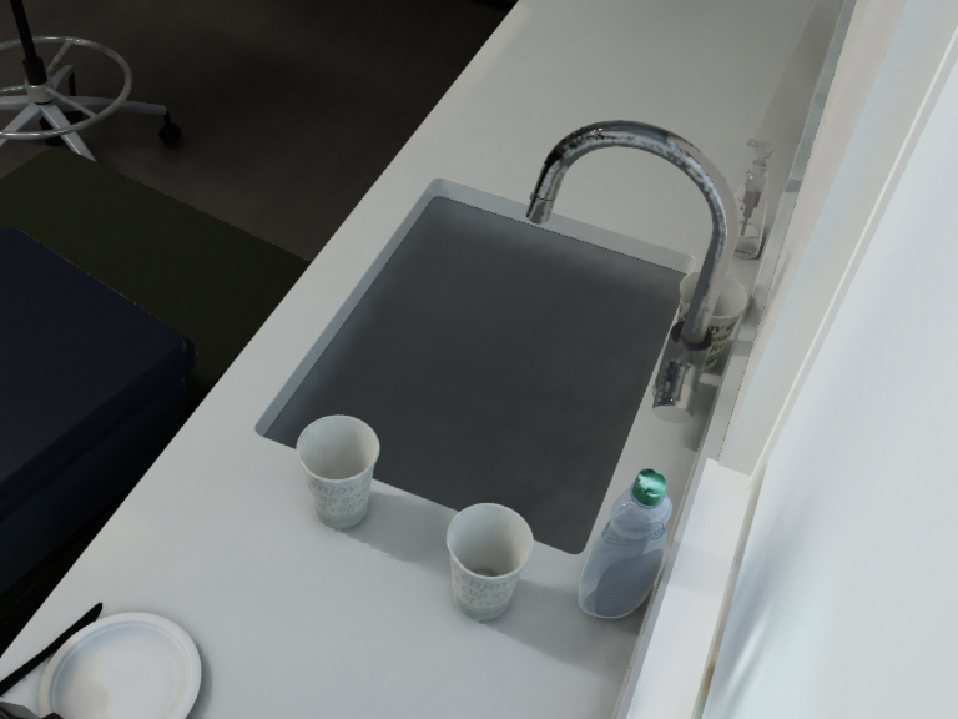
Exceeds 6 inches in width: the paper cup at (479, 588)?
No.
Which has the lower depth value, the office stool or the dish soap bottle?
The dish soap bottle.
Depth comparison between the tap spout and the soap dispenser: which is farther?
The soap dispenser.
Say how far the office stool at (54, 134) is from the paper cup at (479, 588).
Roughly 81 inches.
How long is the paper cup at (479, 588)?
Roughly 5 inches.
